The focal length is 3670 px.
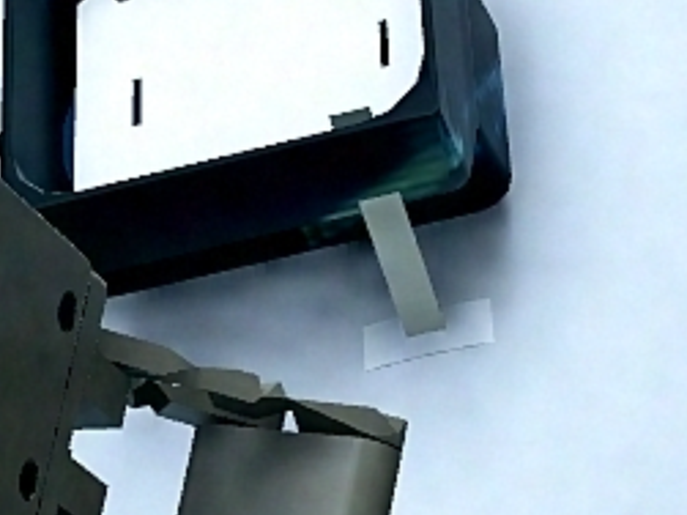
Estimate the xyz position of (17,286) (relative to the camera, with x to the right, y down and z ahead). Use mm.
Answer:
(-41, 4, 463)

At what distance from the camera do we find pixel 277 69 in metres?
0.730

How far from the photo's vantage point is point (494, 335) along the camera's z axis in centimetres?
70.7

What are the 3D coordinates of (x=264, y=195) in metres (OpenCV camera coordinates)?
(-0.015, -0.012, 0.693)

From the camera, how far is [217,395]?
19.76 inches

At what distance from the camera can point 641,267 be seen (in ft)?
2.319

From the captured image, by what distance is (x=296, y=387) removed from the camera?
2.341 ft

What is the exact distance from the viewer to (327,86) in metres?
0.723

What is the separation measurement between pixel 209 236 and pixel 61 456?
22.5 cm

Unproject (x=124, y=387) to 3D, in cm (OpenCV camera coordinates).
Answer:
(-3.0, 1.8, 49.9)

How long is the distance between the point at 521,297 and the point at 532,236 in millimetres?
15

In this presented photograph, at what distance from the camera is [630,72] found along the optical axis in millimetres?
739

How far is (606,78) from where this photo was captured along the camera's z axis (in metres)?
0.740

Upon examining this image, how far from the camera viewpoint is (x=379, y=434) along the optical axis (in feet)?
1.661
